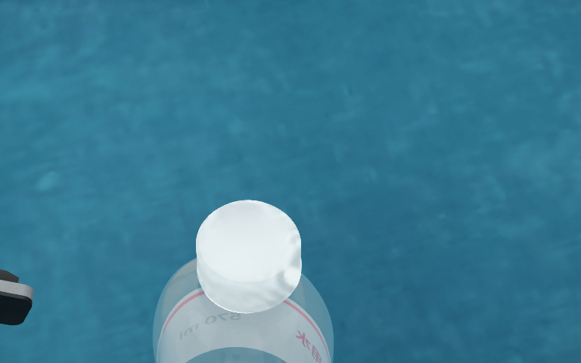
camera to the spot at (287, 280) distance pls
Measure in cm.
About 28.9 centimetres
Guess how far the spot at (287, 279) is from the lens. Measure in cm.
About 28.8 centimetres
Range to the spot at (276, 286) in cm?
About 28.6 centimetres
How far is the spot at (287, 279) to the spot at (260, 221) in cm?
About 1.9 centimetres
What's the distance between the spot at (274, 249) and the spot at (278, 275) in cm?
About 0.8 centimetres
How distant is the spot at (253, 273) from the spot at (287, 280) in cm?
About 1.2 centimetres
